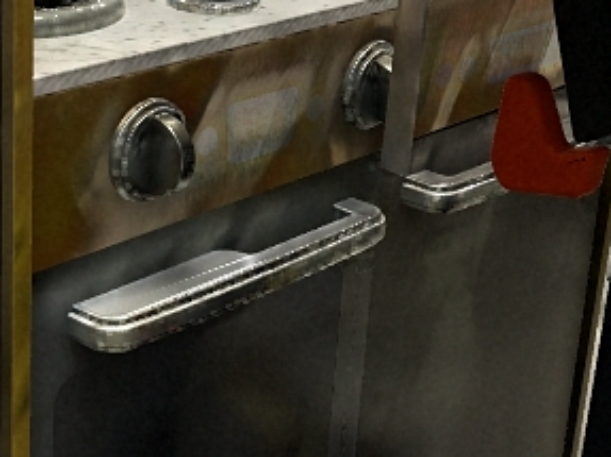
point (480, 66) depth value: 104.7 centimetres
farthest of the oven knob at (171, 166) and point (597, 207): Point (597, 207)
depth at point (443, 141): 105.0 centimetres
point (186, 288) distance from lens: 83.8 centimetres
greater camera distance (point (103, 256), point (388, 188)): Point (388, 188)
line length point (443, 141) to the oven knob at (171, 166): 30.2 centimetres
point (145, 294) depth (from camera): 82.7 centimetres
